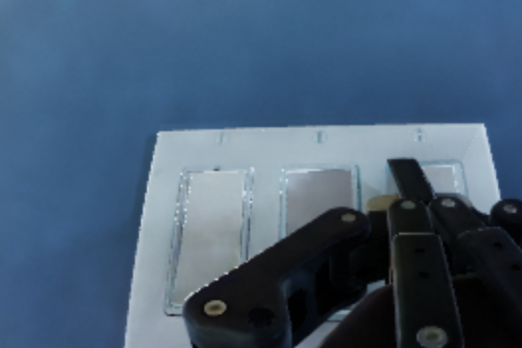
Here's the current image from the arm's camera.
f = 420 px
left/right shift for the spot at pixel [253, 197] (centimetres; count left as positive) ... 6
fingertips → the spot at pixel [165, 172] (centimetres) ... 10
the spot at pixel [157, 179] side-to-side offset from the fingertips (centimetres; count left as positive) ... 11
